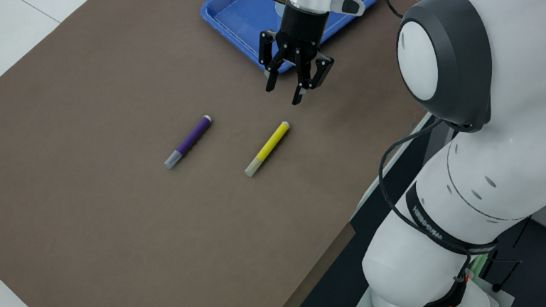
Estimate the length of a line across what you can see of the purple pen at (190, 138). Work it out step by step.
Physical span ~ 9.3 cm
Edges: (179, 152), (209, 116)
Span in the image = sqrt((209 - 179)**2 + (152 - 116)**2) = 47 px
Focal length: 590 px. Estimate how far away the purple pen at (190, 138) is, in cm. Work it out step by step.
Distance = focal length * physical span / span in the image = 590 * 9.3 / 47 = 116.7 cm
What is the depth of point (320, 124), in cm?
113.1
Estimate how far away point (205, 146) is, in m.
1.129
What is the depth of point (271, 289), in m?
0.978
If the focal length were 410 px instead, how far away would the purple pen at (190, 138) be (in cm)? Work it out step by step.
Distance = focal length * physical span / span in the image = 410 * 9.3 / 47 = 81.1 cm
